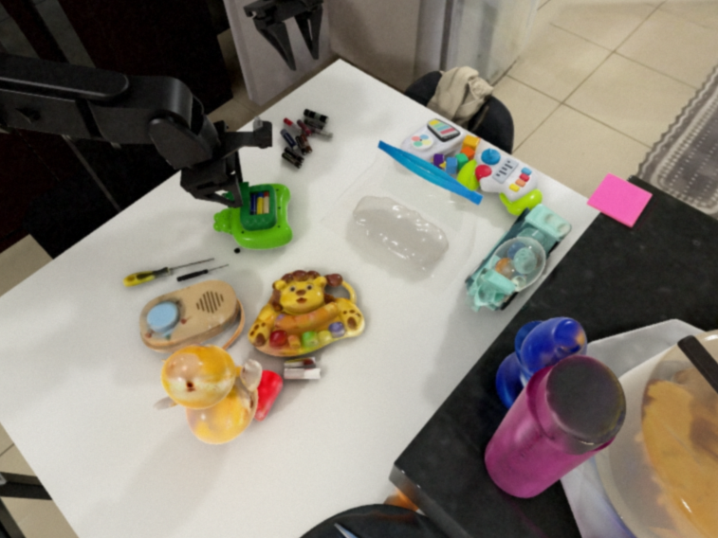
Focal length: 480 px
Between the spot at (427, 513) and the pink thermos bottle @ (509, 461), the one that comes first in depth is the pink thermos bottle @ (509, 461).
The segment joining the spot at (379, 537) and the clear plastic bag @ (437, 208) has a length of 18.2 inches.
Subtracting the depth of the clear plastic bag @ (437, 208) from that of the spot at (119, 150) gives 22.9 inches.
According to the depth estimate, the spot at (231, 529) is 22.8 inches from the camera.
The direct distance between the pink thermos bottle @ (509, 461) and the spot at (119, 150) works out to 51.2 inches.
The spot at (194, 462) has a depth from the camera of 24.4 inches.
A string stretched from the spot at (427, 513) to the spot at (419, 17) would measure 66.6 inches.
